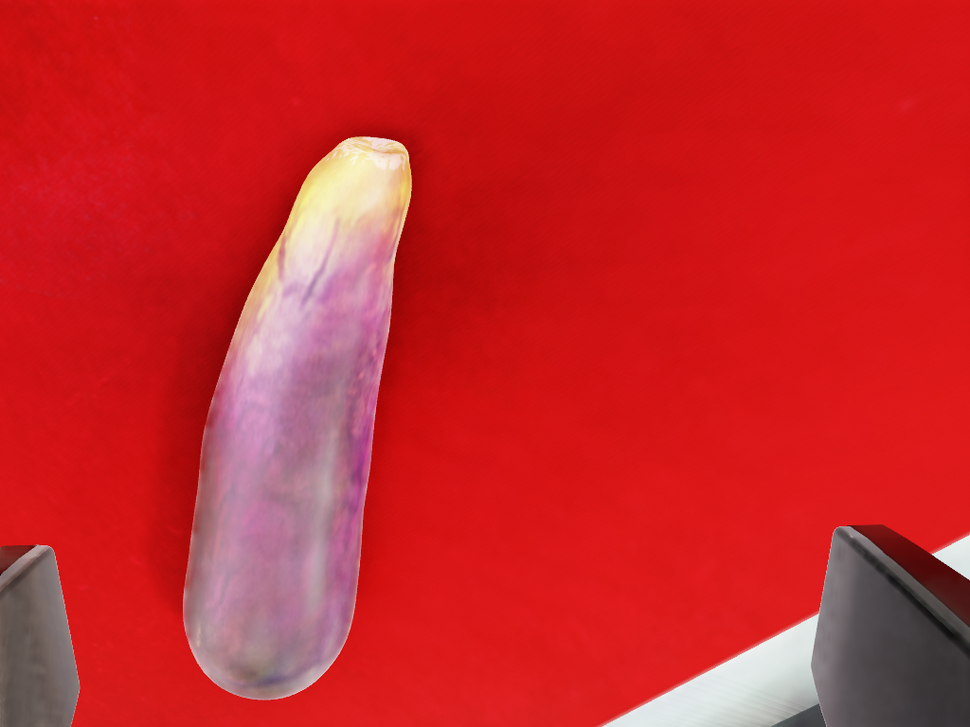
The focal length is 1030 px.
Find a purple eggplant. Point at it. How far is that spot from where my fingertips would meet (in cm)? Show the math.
Where the fingertips would meet: pixel (449, 598), depth ≈ 12.0 cm
Purple eggplant: pixel (312, 310), depth ≈ 21.4 cm
Forward = object depth - fingertip depth = 21.4 - 12.0 = 9.4 cm
Right of the fingertips ≈ -3.2 cm
Down from the fingertips ≈ -3.8 cm
Distance = √(forward² + right² + down²) = √(9.4² + (-3.2)² + (-3.8)²) = 10.6 cm
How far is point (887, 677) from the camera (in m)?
0.103
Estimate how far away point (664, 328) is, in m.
0.254
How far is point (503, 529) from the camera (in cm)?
28.7
